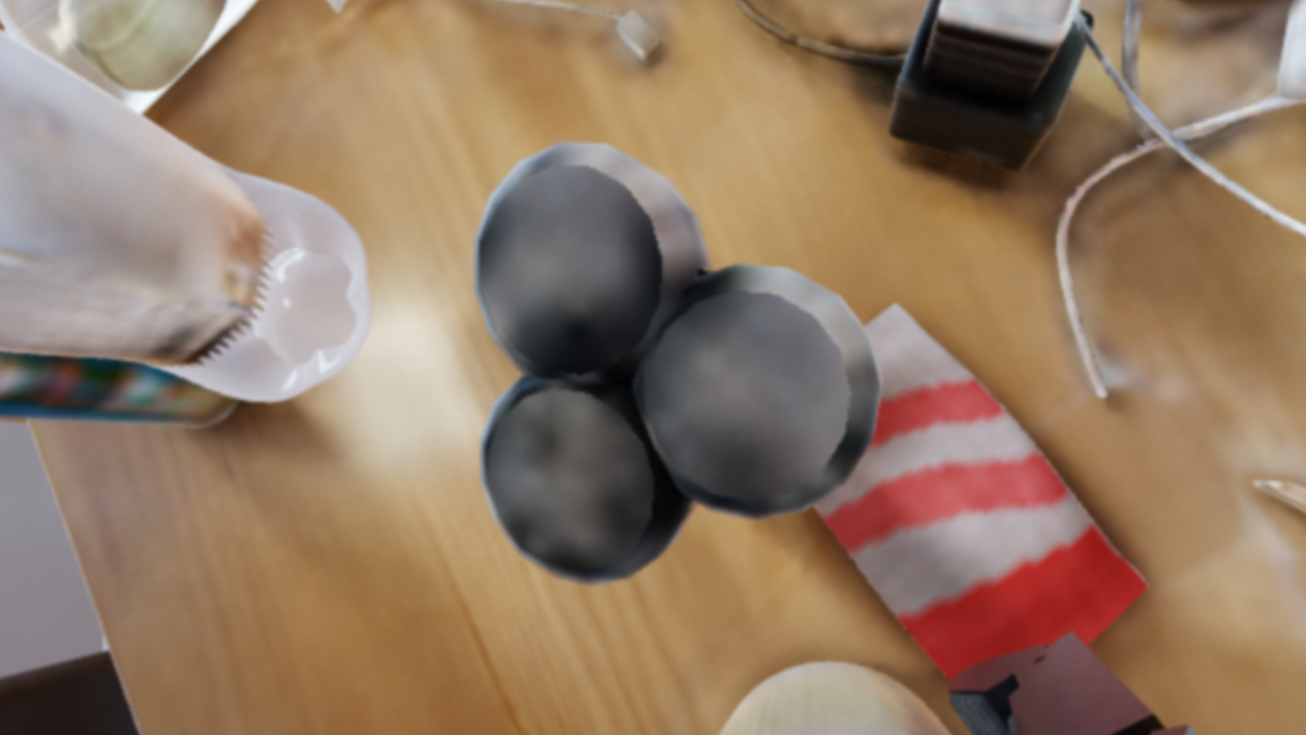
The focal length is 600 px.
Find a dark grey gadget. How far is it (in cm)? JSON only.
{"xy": [772, 388], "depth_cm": 6.5}
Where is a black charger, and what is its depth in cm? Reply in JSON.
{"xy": [1008, 53], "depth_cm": 15.8}
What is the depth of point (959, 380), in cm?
19.2
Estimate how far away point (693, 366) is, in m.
0.07
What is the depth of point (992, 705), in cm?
13.3
